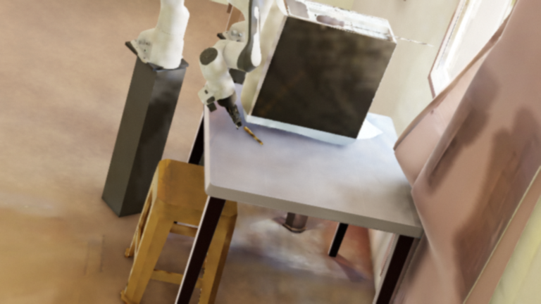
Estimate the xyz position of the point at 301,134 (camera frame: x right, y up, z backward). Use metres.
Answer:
(0.117, 0.064, -4.393)

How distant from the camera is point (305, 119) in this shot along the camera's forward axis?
14.230 feet

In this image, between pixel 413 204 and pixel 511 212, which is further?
pixel 413 204

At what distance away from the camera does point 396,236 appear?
163.75 inches

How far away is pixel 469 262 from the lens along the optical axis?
12.086 ft

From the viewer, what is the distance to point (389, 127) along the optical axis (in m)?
4.669

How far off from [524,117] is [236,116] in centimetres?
108.2

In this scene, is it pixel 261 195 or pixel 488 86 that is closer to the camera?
pixel 488 86

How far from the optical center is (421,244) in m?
4.085

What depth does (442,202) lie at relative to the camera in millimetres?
3828

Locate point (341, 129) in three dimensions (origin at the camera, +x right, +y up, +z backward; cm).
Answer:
(26.5, 8.5, -437.9)

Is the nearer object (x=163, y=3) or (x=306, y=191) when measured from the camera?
(x=306, y=191)

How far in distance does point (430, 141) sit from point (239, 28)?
1.141m

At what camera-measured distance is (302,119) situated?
4.336 m

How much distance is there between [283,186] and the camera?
160.46 inches

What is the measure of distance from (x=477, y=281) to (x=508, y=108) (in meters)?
0.541

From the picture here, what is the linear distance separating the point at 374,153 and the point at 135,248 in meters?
0.974
